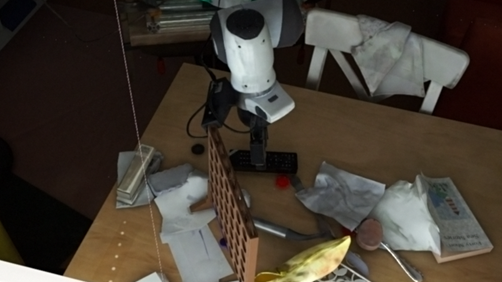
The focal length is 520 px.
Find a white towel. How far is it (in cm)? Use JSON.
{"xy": [385, 39], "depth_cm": 133.6}
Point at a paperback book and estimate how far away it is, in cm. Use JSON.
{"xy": [460, 220], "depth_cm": 112.7}
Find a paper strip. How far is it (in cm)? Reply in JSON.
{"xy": [193, 253], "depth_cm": 104.8}
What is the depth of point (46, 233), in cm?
190.3
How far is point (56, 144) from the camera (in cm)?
219.2
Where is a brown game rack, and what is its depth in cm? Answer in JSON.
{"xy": [220, 168], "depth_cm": 91.2}
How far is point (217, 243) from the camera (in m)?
1.068
